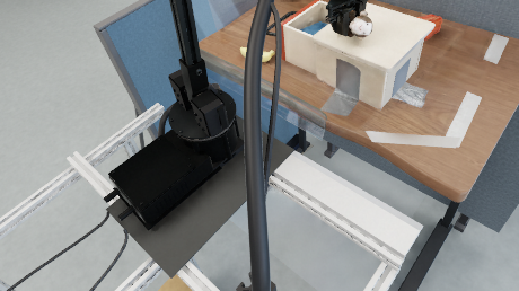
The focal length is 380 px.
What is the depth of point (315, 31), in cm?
76.9
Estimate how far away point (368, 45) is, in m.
0.621
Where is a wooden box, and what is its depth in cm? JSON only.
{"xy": [380, 51], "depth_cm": 60.7}
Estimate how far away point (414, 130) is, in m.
0.611
